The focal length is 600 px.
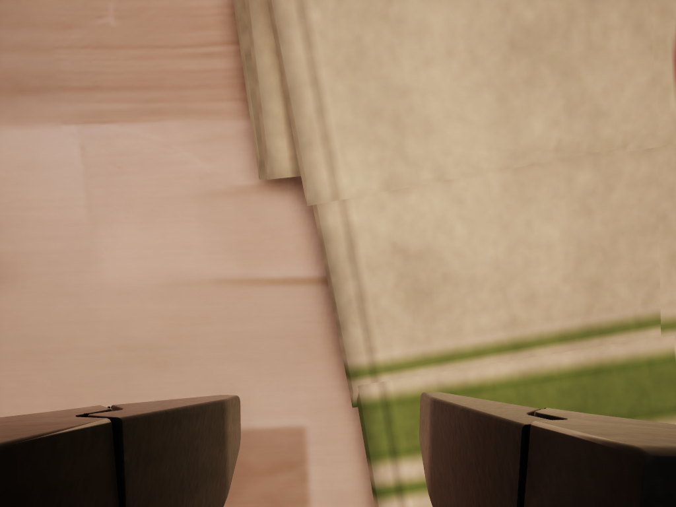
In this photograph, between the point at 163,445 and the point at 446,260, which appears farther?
the point at 446,260

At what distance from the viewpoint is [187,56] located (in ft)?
0.509

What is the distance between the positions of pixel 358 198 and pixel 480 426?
8.2 cm

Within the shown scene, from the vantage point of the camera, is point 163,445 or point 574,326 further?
point 574,326

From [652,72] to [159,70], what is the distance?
0.123 meters

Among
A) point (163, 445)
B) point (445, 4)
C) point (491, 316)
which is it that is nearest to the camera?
point (163, 445)

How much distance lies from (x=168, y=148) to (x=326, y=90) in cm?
4.7

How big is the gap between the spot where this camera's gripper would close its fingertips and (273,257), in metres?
0.058

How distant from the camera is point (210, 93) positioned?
0.157m

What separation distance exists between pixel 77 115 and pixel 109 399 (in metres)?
0.080

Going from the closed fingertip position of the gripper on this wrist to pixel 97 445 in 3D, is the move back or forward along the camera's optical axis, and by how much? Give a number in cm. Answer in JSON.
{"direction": "back", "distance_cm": 5.5}

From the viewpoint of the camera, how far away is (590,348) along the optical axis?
0.163 meters

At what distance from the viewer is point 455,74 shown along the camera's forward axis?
0.143 m

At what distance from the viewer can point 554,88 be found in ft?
0.470

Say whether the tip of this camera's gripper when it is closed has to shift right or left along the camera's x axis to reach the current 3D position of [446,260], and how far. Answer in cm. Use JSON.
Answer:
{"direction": "right", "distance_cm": 3.0}

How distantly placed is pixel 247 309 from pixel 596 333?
9.6 centimetres

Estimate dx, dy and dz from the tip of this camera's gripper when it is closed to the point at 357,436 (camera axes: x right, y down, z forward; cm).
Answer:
(0.7, 2.2, 5.6)

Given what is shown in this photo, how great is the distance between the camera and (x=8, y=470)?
0.157 ft

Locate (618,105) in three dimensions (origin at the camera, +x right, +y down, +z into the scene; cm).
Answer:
(6.8, -3.6, 14.4)

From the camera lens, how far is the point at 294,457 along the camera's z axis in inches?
6.85

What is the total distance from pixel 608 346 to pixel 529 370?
22mm

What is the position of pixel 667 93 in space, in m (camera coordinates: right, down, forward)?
(0.079, -0.038, 0.143)

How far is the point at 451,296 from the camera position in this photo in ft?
0.519

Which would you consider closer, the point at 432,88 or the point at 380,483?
the point at 432,88

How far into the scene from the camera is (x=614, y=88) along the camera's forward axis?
0.143 meters

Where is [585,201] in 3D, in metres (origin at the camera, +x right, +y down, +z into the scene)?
(0.063, -0.013, 0.151)

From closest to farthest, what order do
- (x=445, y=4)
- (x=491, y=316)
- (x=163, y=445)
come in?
(x=163, y=445) → (x=445, y=4) → (x=491, y=316)
